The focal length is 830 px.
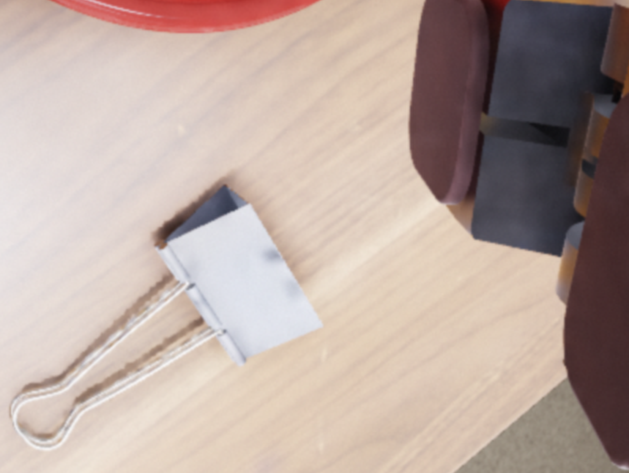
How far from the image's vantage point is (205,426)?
0.947 feet

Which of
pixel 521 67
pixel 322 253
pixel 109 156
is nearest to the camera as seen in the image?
pixel 521 67

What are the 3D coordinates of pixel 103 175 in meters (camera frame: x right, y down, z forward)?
(-0.065, -0.019, 0.251)

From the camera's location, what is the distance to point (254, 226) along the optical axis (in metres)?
0.253

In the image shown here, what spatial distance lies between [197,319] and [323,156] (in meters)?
0.070

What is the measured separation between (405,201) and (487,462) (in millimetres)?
1412

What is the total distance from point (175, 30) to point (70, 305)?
0.331 feet

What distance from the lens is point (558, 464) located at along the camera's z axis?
5.604 ft

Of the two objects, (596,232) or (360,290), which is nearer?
(596,232)

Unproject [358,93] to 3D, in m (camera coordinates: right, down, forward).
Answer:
(0.015, -0.048, 0.287)

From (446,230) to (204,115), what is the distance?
0.354 ft

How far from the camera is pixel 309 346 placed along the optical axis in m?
0.302

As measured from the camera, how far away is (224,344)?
0.271 m

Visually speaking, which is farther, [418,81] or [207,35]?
[207,35]

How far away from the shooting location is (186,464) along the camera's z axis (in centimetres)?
28.9

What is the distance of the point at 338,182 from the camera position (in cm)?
29.1

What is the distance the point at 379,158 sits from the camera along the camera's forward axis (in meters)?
0.297
